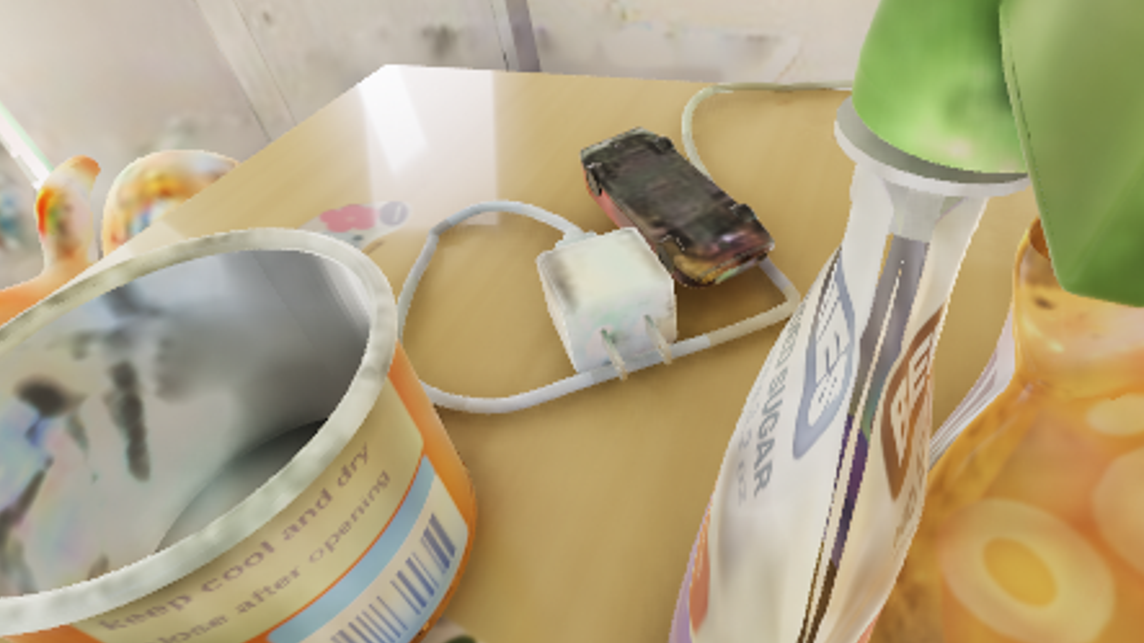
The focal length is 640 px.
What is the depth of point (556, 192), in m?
0.252
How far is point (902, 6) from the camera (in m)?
0.040
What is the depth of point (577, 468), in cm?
15.9
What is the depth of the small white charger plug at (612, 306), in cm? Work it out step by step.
Real size: about 3.4 cm
Edges: (555, 325), (674, 286)
Size in pixels = sqrt((674 - 555)^2 + (325 - 286)^2) = 125 px
Depth = focal length * real size / size in pixels = 640 * 3.4 / 125 = 17.4 cm
